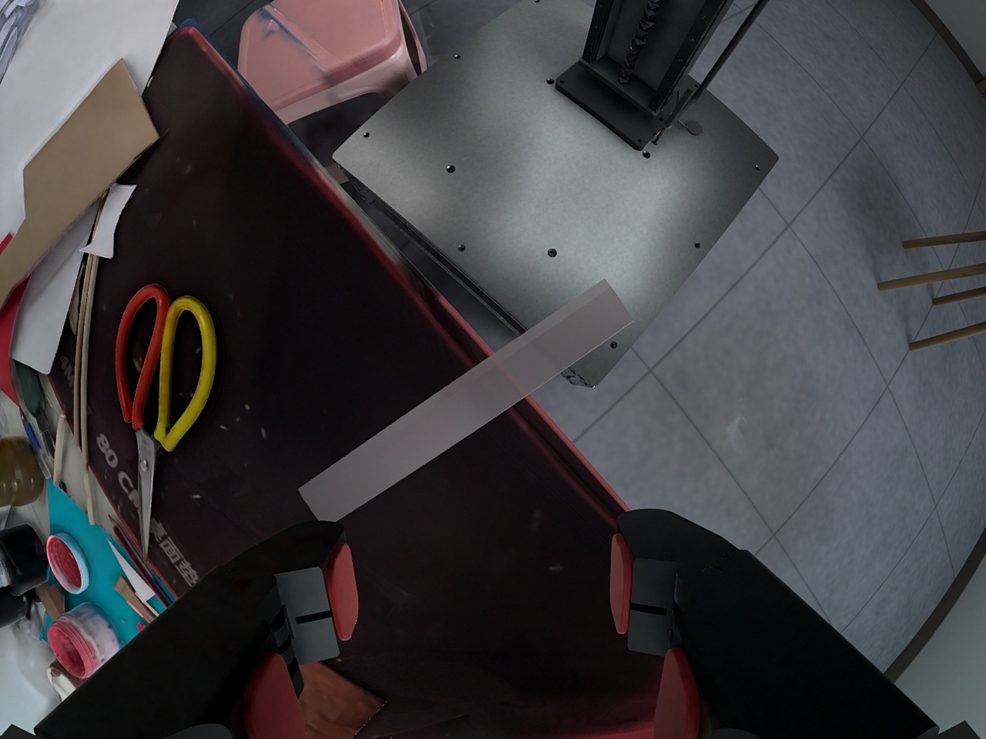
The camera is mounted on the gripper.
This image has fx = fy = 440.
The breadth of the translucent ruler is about 2.8 cm.
